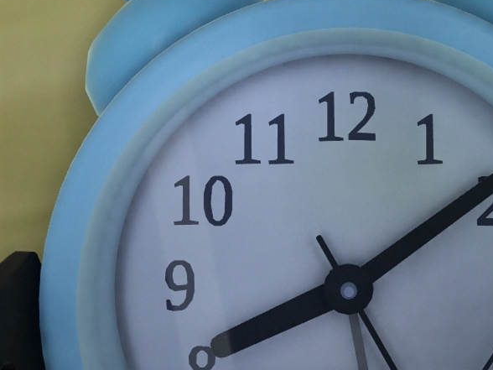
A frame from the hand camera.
Distance from the fingertips to the spot at x=139, y=11: 5 cm.
I need to move sideways to line up with the spot at x=177, y=58, and the move is 2 cm to the left.
The camera is separated from the spot at x=177, y=58 by 10 cm.
